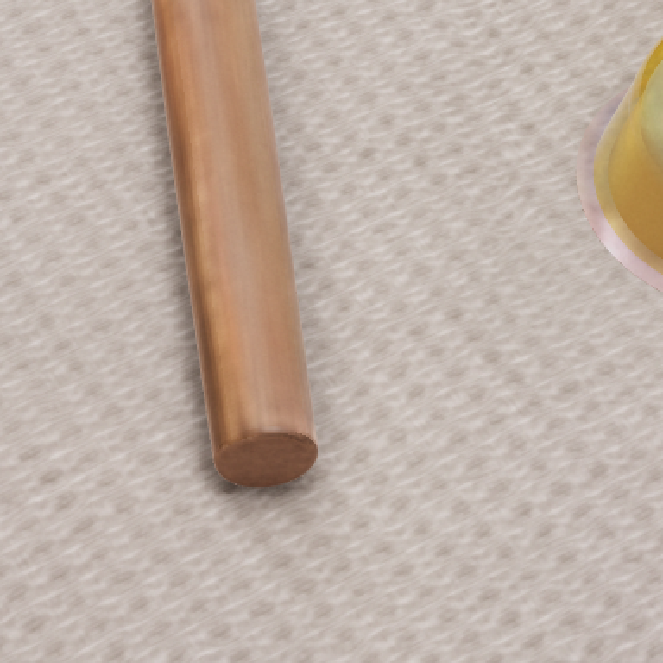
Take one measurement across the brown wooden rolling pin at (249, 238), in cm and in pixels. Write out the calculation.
Actual size ~ 2.7 cm
Opposite edges: (183, 247), (289, 233)
Size in pixels = sqrt((289 - 183)**2 + (247 - 233)**2) = 107 px
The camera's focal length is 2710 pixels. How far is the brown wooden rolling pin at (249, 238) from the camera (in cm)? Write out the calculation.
Depth = focal length * actual size / size in pixels = 2710 * 2.7 / 107 = 68.4 cm
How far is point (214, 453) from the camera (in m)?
0.65
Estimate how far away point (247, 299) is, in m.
0.66
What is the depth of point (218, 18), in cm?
71.0
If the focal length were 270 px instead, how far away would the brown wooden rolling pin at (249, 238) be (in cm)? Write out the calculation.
Depth = focal length * actual size / size in pixels = 270 * 2.7 / 107 = 6.8 cm
